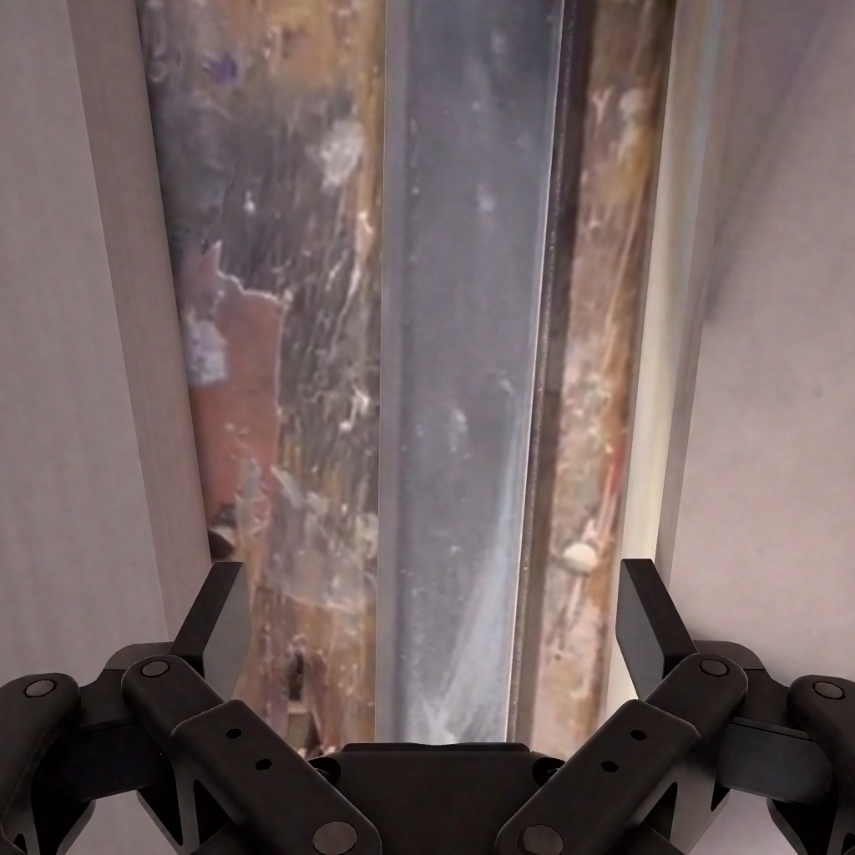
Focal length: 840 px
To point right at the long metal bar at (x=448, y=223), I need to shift 0.5 centimetres right and 7.8 centimetres up.
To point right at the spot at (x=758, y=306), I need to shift 7.7 centimetres right and 6.4 centimetres up.
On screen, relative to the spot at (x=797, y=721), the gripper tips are higher.
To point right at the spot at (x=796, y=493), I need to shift 9.3 centimetres right and 1.6 centimetres up.
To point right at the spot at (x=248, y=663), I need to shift 6.7 centimetres left and 7.9 centimetres down.
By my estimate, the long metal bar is 24.9 centimetres from the camera.
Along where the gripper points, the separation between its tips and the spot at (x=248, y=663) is 7.6 centimetres.
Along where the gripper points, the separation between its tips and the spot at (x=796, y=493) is 1.2 centimetres.
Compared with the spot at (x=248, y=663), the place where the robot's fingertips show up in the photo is higher.
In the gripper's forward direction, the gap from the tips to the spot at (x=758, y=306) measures 1.2 centimetres.
